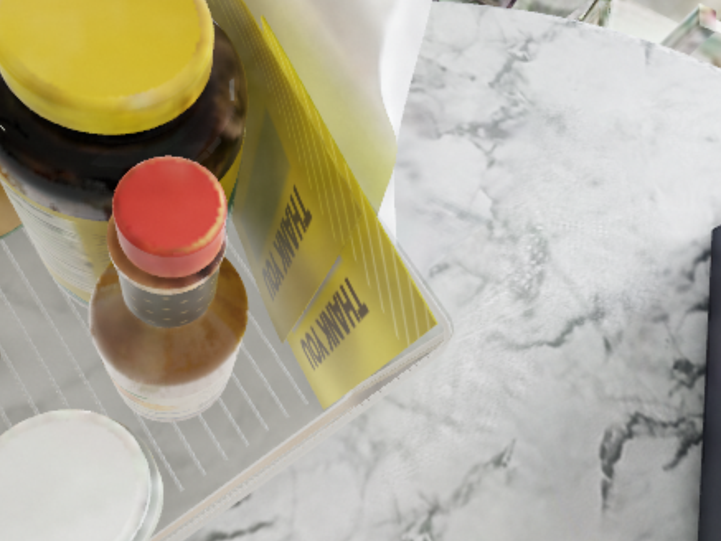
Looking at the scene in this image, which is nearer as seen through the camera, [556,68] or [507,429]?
[507,429]

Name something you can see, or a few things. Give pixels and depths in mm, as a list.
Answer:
- red capped sauce bottle [149,324]: 190 mm

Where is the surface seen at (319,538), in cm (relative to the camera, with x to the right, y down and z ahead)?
(-1.8, 11.9, 30.3)

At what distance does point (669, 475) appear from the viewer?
35.3 cm

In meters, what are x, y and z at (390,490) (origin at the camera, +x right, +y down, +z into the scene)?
(0.014, 0.103, 0.317)

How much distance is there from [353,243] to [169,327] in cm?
5.9

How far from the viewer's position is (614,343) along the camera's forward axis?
1.220 feet

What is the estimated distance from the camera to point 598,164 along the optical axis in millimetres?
412

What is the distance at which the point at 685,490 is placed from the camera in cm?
35.3

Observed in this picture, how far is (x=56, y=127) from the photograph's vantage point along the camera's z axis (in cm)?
18.4

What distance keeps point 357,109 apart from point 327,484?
0.187 metres

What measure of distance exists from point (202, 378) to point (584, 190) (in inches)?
10.96

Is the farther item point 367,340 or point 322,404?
point 322,404

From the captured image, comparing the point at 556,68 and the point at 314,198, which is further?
the point at 556,68

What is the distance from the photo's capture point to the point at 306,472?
311mm

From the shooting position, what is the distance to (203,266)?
155 mm

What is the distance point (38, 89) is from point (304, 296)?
12.3 cm

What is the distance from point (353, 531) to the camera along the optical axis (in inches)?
12.10
